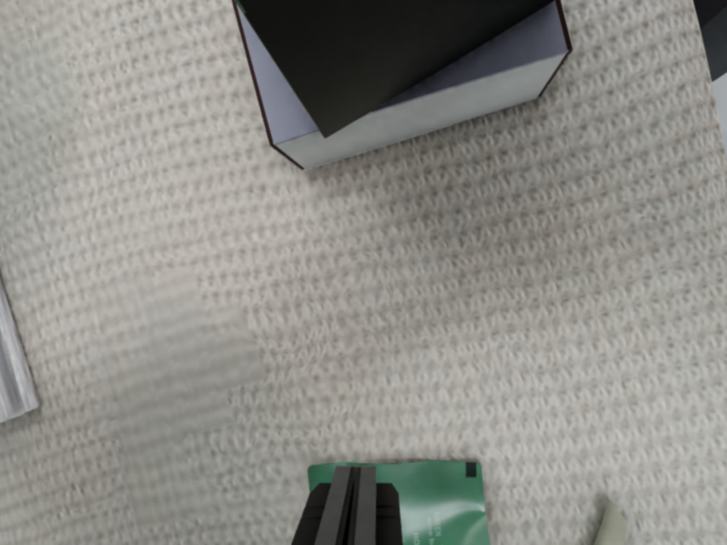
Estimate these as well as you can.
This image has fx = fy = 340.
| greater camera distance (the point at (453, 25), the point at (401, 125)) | The point at (401, 125) |
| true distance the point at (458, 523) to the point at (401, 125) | 8.0 inches |
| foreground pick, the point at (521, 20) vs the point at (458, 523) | The point at (521, 20) |
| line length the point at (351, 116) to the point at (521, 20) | 3.0 inches |
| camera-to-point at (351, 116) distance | 5.4 inches |
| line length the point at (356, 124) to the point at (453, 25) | 2.1 inches |
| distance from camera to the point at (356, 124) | 6.0 inches |
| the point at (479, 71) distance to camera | 5.3 inches |
